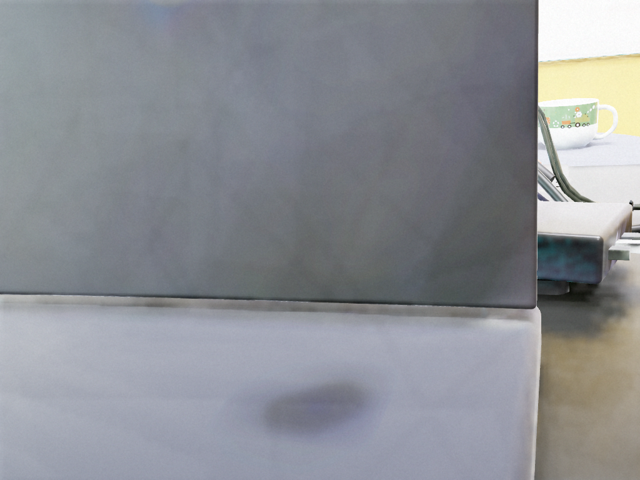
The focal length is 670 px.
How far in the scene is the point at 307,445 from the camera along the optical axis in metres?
0.279

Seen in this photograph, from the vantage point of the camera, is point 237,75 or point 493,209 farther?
point 237,75

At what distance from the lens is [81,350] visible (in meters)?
0.394

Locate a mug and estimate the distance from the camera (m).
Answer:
(565, 125), 1.291 m

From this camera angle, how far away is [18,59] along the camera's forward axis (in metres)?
0.473

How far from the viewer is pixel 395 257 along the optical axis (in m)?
0.396

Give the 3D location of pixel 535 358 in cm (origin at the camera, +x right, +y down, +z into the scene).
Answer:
(11.1, 6.1, 34.3)

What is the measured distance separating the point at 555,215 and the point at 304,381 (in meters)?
0.294

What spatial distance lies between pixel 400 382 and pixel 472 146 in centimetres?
14.2

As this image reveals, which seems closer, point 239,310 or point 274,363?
point 274,363

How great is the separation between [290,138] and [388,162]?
0.207 feet

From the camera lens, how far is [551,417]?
0.348 m

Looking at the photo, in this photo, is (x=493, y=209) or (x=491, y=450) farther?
(x=493, y=209)

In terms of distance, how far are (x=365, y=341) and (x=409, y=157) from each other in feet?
0.359

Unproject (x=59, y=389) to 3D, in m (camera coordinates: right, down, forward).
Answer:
(-0.136, 0.078, 0.350)

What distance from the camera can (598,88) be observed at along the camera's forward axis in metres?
2.484

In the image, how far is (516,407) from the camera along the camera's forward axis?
0.292m

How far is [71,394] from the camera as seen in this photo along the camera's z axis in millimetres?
343
